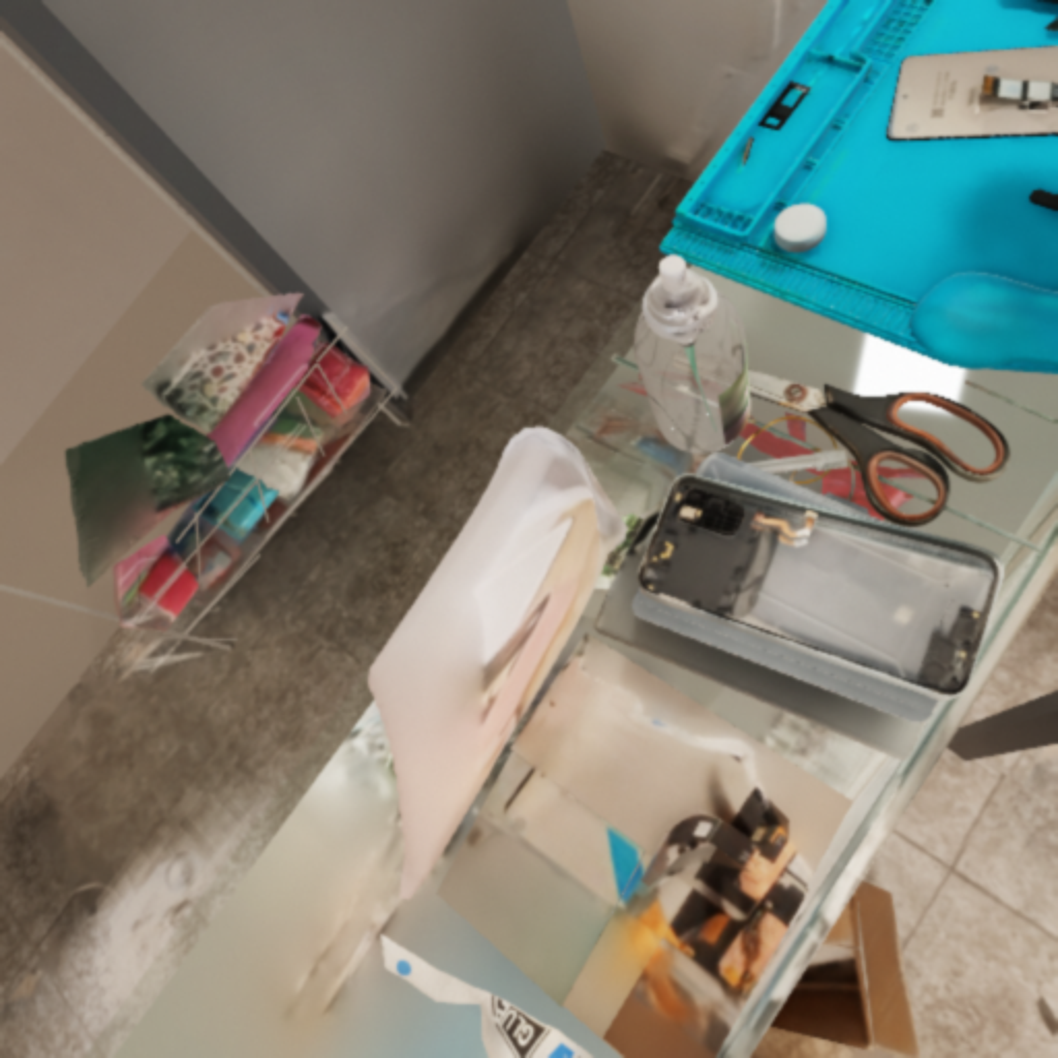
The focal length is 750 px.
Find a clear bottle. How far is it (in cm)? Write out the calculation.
Pixel: (695, 370)
Edge pixels: (647, 391), (747, 360)
Size in the image = sqrt((747 - 647)^2 + (391 - 360)^2) = 105 px
True size ≈ 5.7 cm
Depth = focal length * true size / size in the image = 750 * 5.7 / 105 = 40.7 cm
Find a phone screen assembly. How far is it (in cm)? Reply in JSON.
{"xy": [953, 81], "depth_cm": 51.4}
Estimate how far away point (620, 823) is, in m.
0.43
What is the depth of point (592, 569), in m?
0.44
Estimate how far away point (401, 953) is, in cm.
43.7
